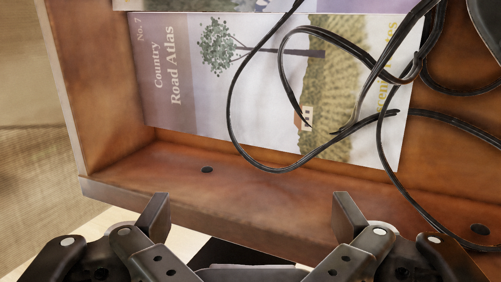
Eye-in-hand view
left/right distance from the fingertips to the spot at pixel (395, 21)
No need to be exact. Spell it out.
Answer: right by eight centimetres
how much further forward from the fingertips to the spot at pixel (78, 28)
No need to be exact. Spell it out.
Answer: eight centimetres
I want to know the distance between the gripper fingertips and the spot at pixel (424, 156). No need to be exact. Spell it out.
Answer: twelve centimetres
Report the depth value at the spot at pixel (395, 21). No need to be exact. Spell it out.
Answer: nineteen centimetres
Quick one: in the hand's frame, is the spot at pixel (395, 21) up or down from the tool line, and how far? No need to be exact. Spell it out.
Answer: up by ten centimetres
